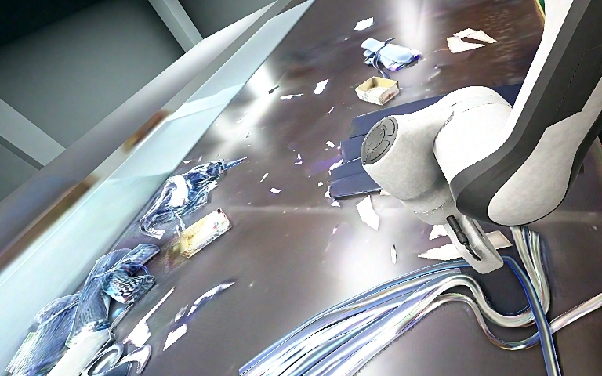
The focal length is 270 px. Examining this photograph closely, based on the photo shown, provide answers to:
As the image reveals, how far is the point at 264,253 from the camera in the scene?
75.3 cm

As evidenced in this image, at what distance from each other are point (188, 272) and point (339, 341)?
0.54m

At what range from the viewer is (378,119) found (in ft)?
3.02

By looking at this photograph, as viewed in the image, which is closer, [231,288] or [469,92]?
[469,92]

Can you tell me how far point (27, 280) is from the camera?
128.9 cm

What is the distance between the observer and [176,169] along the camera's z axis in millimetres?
1454

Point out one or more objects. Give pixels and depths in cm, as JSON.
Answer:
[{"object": "white paper scrap", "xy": [451, 253], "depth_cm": 52.9}]

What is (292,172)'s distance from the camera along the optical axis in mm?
958

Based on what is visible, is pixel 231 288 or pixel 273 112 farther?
pixel 273 112

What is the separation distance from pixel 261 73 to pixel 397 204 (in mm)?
1703

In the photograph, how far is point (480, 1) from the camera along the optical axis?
122.3 cm

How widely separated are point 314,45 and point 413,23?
714 mm

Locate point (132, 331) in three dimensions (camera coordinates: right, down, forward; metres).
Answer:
(-0.485, 0.415, 0.768)

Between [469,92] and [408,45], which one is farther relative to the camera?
[408,45]

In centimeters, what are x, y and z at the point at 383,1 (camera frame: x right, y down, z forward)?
(58.4, -132.0, 188.3)

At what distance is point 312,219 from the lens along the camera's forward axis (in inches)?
29.92

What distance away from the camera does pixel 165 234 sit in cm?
105.1
